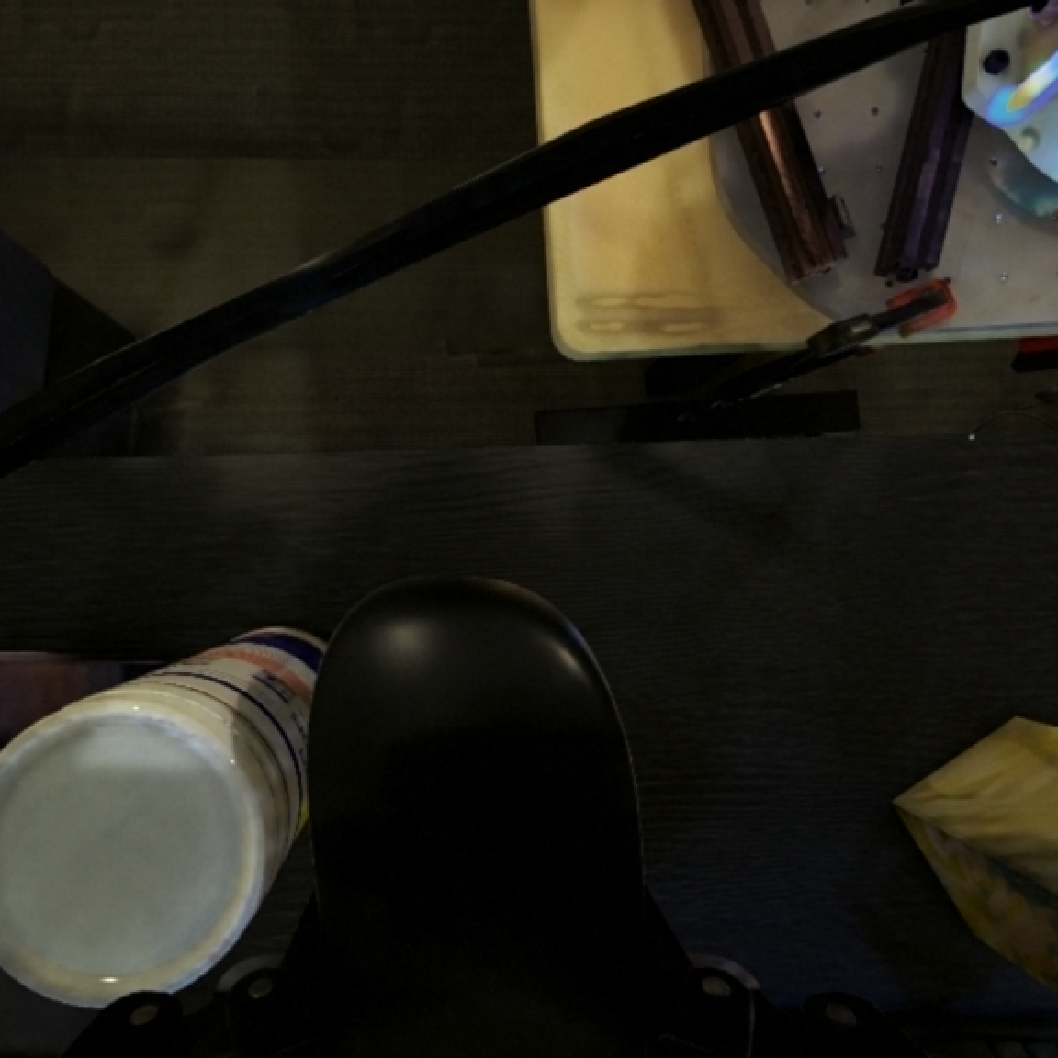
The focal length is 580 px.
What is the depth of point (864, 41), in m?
0.08
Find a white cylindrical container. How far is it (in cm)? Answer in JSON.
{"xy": [54, 856], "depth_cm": 20.6}
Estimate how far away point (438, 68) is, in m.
1.18
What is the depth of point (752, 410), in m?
1.07
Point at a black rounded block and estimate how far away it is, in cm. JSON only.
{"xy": [428, 834], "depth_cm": 11.9}
